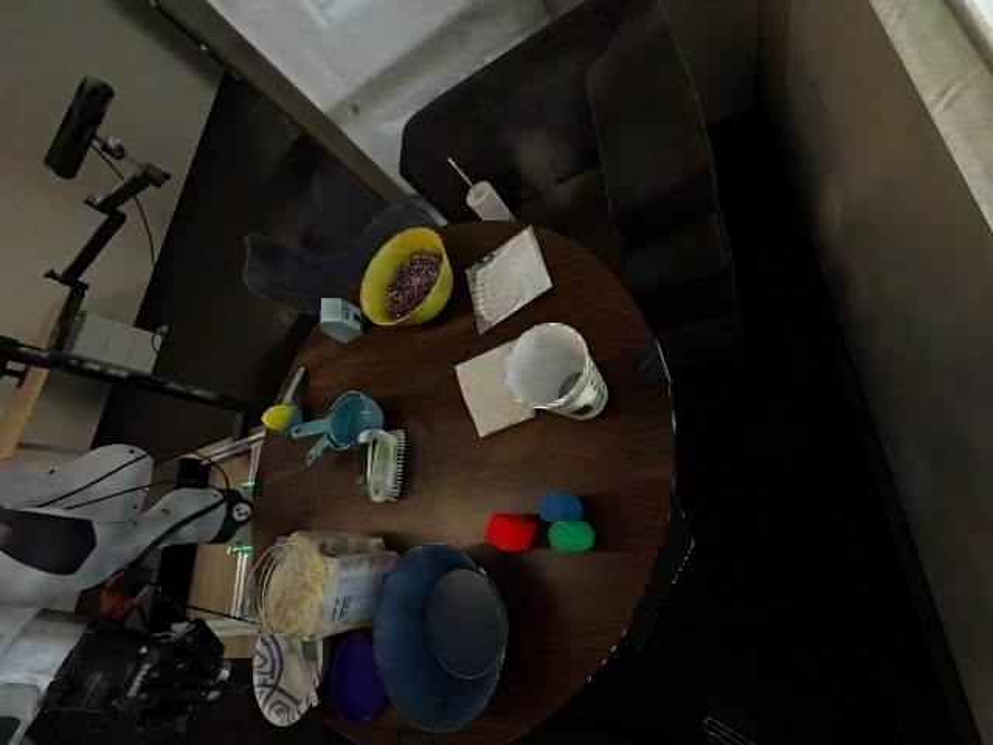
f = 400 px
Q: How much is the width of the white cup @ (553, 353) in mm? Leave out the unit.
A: 85
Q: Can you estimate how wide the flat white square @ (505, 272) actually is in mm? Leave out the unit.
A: 125
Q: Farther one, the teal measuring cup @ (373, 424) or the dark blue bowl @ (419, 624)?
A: teal measuring cup
